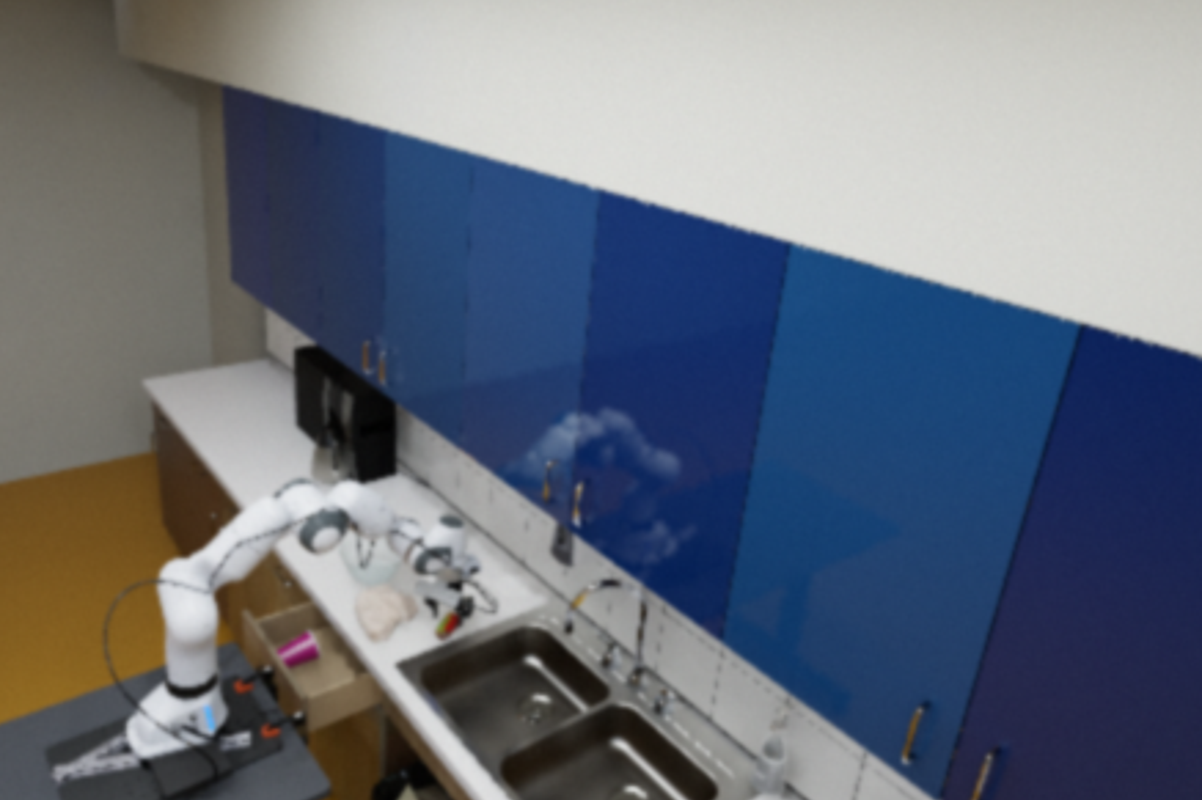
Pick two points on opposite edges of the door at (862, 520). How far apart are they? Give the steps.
Actual span ~ 43.5 cm
Edges: (748, 489), (1012, 562)
Span in pixels = sqrt((1012 - 748)**2 + (562 - 489)**2) = 274 px
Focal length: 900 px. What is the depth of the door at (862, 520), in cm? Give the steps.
Distance from the camera = focal length * actual span / span in pixels = 900 * 43.5 / 274 = 142.9 cm
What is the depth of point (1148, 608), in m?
1.088
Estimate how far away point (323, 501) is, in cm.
212.0
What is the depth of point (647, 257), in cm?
168.7
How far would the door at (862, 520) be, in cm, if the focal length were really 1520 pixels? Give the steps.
Distance from the camera = focal length * actual span / span in pixels = 1520 * 43.5 / 274 = 241.3 cm
